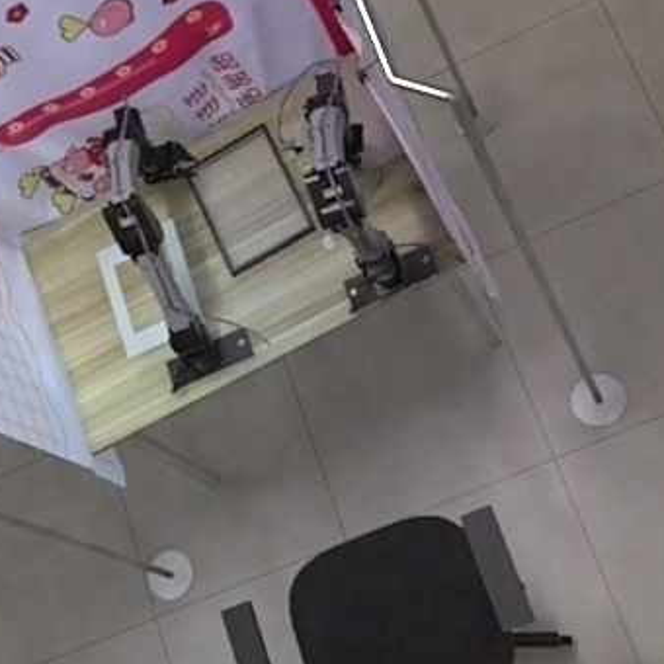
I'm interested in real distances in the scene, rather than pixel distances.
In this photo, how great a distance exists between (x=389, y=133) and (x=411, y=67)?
3.140ft

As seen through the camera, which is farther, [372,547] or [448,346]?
[448,346]

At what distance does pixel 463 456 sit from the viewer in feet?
12.07

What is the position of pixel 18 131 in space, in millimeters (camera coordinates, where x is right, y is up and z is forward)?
(-712, 455, 3066)

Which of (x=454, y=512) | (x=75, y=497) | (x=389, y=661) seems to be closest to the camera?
(x=389, y=661)

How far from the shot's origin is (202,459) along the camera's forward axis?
3906 millimetres

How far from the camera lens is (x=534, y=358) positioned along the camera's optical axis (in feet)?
12.15

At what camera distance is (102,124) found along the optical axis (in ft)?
10.37

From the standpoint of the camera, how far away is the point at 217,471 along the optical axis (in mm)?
3880

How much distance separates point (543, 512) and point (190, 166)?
127.8cm

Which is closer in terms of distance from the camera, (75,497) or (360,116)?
(360,116)

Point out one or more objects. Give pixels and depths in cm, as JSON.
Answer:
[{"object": "office chair", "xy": [454, 602], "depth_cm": 308.2}, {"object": "white mat insert", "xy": [110, 254], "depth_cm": 332.9}]

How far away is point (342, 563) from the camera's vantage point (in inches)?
125.48

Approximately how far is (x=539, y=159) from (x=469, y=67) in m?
0.37

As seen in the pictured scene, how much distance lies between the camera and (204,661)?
3719 millimetres

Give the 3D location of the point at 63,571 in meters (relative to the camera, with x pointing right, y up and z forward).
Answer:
(-0.793, -0.707, 3.932)

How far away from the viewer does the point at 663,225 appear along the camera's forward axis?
3.71 meters

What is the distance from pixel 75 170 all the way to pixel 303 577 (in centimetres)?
112.4
